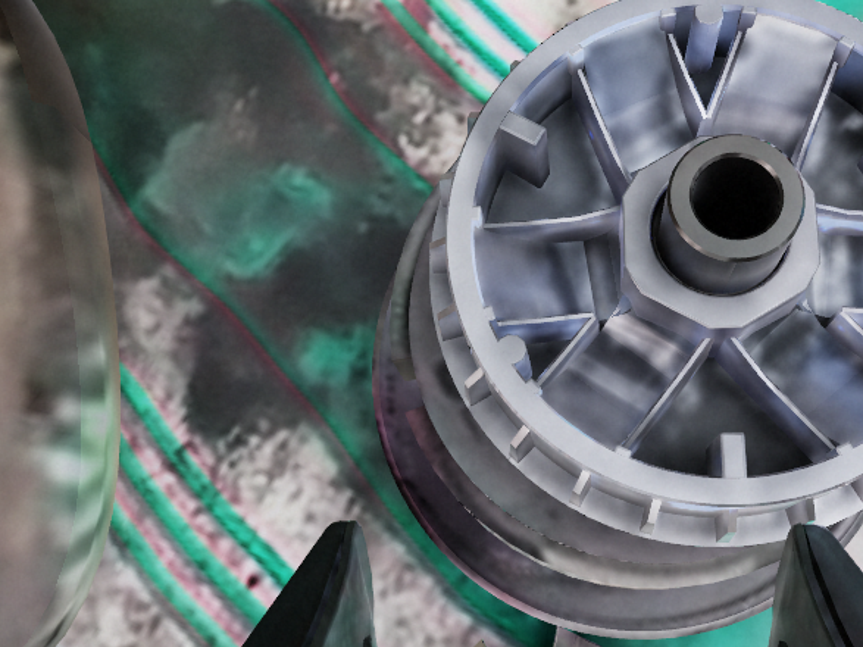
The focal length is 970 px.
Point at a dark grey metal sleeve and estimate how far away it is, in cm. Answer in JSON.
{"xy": [738, 219], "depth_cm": 19.6}
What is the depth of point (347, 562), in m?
0.099
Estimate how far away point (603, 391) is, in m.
0.193
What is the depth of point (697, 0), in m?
0.195
